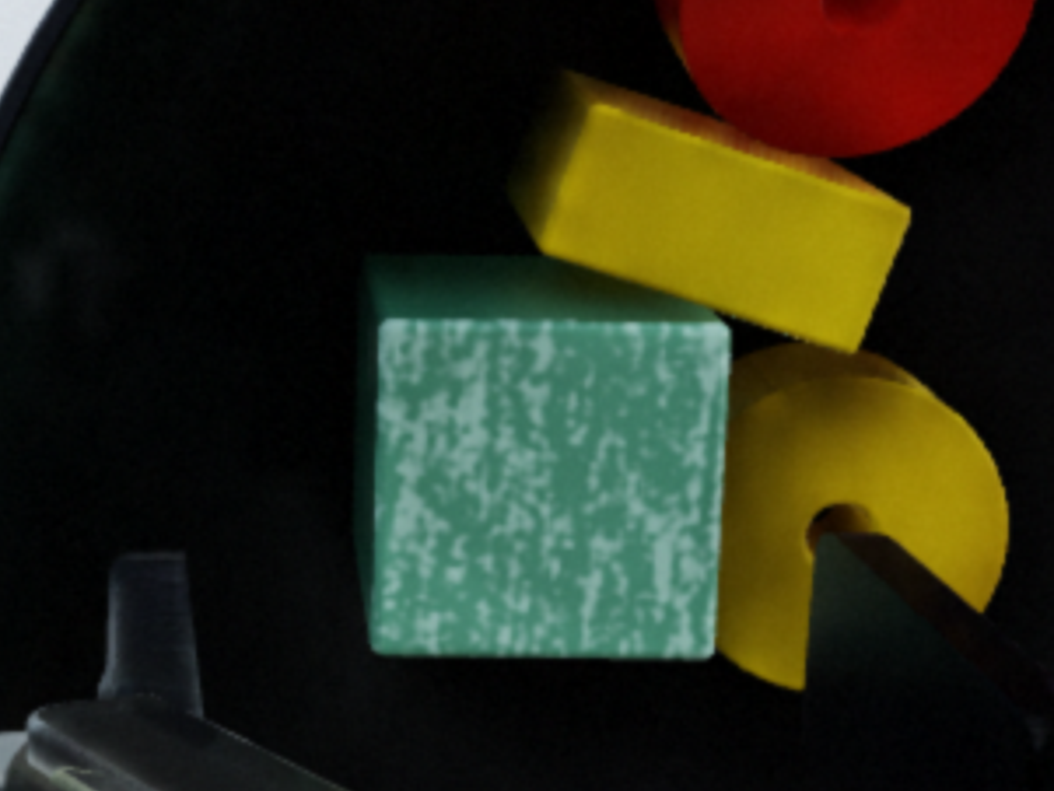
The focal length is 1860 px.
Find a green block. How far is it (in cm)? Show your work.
Pixel: (576, 460)
Endpoints: (354, 456), (724, 456)
Span in the image = 724 - 354 = 370 px
True span ~ 3.6 cm
Depth = focal length * true span / span in the image = 1860 * 3.6 / 370 = 18.1 cm
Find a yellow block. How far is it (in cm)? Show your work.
Pixel: (604, 176)
Endpoints: (518, 149), (888, 272)
Span in the image = sqrt((888 - 518)**2 + (272 - 149)**2) = 390 px
True span ~ 3.9 cm
Depth = focal length * true span / span in the image = 1860 * 3.9 / 390 = 18.6 cm
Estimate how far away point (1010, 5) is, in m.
0.181
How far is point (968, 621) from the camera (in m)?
0.146
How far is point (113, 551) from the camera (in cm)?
18.3
